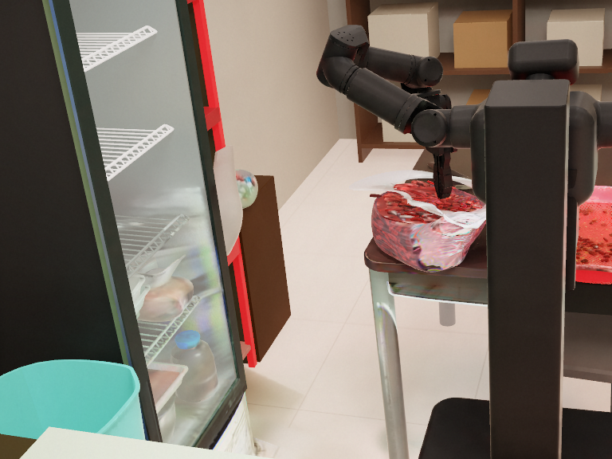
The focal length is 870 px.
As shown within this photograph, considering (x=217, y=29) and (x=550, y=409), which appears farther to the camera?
(x=217, y=29)

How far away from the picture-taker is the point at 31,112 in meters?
1.901

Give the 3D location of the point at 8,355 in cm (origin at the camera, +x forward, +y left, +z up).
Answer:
(225.8, 77.5, -32.9)

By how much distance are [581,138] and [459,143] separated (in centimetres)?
29.4

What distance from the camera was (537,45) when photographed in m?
1.914

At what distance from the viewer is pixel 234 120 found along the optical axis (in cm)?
408.1

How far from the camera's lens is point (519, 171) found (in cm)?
165.8

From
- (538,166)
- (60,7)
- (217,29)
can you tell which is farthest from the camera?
(217,29)

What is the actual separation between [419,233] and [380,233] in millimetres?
132

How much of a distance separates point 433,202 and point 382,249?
0.645 feet

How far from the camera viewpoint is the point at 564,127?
160.2 centimetres

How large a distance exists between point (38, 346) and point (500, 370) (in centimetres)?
115.2

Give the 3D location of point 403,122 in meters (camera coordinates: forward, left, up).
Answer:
(2.005, -0.226, 0.248)

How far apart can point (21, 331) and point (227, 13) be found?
7.140 ft

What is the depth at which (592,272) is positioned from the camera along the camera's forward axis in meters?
2.112

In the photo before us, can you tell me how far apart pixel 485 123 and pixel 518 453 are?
775 mm

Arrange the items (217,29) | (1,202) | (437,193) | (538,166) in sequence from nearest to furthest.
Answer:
(538,166) < (1,202) < (437,193) < (217,29)

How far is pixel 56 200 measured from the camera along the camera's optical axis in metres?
1.984

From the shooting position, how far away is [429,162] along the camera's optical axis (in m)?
2.991

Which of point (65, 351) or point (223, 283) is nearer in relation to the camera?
point (65, 351)

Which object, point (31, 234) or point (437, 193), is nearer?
point (31, 234)

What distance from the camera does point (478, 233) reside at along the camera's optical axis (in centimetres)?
237.5

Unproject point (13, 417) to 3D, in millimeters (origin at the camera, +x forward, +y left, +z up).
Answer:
(2111, 713, -459)
